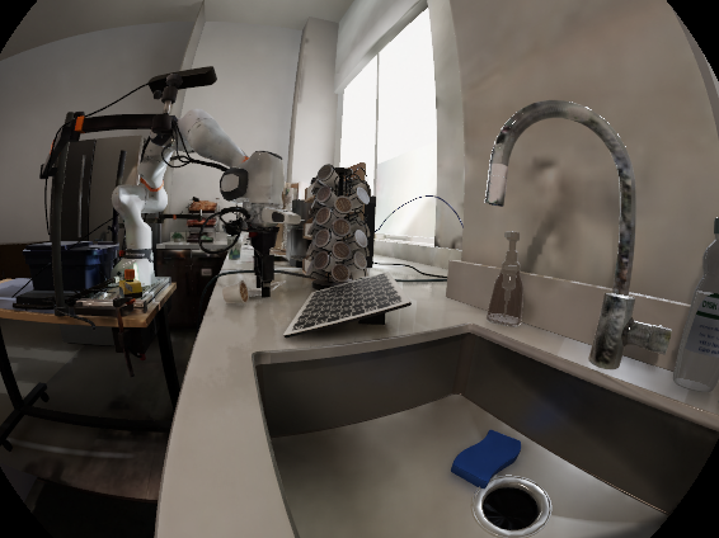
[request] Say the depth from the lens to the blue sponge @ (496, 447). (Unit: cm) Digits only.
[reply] 35.0
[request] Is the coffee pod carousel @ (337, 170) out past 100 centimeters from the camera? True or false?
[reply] false
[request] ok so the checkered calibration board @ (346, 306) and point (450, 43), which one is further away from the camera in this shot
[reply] point (450, 43)
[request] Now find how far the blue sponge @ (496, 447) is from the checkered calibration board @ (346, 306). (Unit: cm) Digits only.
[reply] 35.2
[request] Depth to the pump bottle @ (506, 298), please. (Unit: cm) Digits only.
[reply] 48.9
